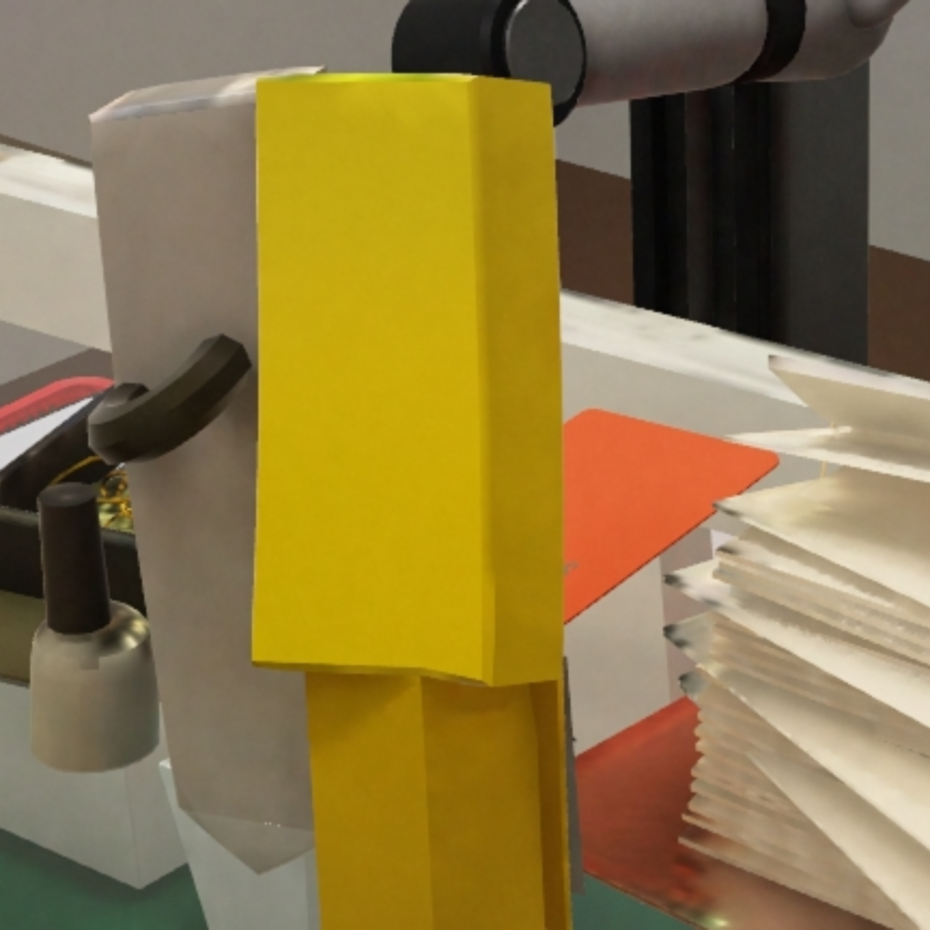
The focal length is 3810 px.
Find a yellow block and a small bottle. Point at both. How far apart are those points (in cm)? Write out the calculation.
Yellow block: at (412, 638), depth ≈ 80.2 cm
Small bottle: at (91, 692), depth ≈ 94.8 cm
Difference in the image plane ≈ 8.5 cm
Depth difference = 94.8 - 80.2 = 14.6 cm
Total distance = √(difference in the image plane² + depth difference²) = √(8.5² + 14.6²) = 16.9 cm
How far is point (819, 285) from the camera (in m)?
2.168
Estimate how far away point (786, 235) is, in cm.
212.6
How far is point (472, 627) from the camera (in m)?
0.793
